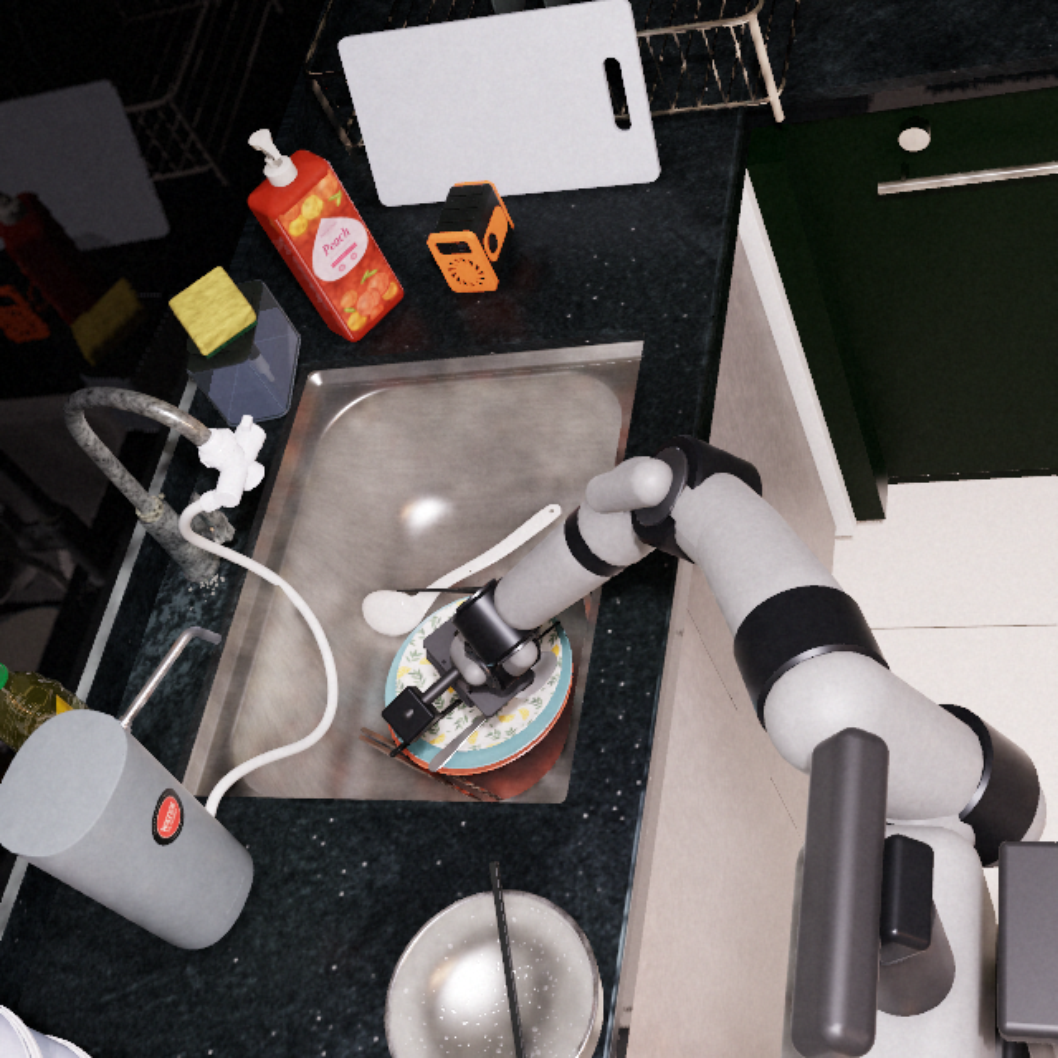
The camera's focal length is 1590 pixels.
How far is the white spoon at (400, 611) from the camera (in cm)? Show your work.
Real size ≈ 5.1 cm
Endpoints: (400, 634), (401, 593)
Apparent size = √((401 - 400)² + (634 - 593)²) = 41 px
Distance from the camera = focal length · real size / apparent size = 1590 · 5.1 / 41 = 197.8 cm
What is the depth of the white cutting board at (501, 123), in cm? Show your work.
Real size ≈ 21.0 cm
Endpoints: (486, 16), (512, 195)
Apparent size = √((512 - 486)² + (195 - 16)²) = 181 px
Distance from the camera = focal length · real size / apparent size = 1590 · 21.0 / 181 = 184.5 cm
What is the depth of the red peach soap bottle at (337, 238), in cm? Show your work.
Real size ≈ 9.7 cm
Endpoints: (291, 269), (363, 222)
Apparent size = √((363 - 291)² + (269 - 222)²) = 86 px
Distance from the camera = focal length · real size / apparent size = 1590 · 9.7 / 86 = 179.3 cm
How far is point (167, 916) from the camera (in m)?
1.394
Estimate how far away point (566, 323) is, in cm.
175.8
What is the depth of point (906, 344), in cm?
220.2
